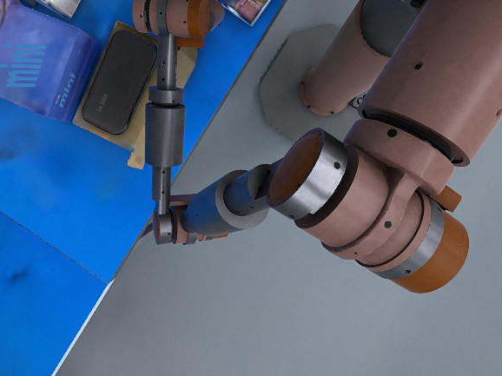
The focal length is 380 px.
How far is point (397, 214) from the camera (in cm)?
27.0
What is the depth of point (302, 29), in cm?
153.8
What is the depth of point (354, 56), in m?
0.838
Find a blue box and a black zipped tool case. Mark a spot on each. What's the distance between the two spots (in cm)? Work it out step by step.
Blue box: pixel (52, 86), depth: about 77.6 cm
Black zipped tool case: pixel (139, 62), depth: about 77.6 cm
Gap in the image plane: about 18.6 cm
Depth gap = 77.6 - 77.6 = 0.0 cm
Total distance = sqrt(gap in the image plane^2 + depth gap^2) = sqrt(18.6^2 + 0.0^2) = 18.6 cm
